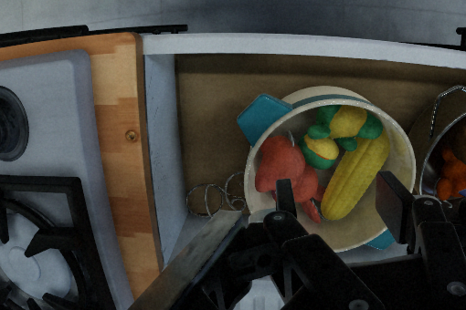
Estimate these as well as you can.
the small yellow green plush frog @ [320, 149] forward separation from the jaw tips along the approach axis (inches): 3.5
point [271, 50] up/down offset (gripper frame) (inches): up: 2.6
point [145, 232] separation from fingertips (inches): 5.1
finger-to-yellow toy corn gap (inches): 4.0
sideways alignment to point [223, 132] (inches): left: 2.7
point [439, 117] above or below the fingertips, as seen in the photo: above
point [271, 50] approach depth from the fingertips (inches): 1.7
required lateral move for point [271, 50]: left
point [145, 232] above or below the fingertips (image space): below
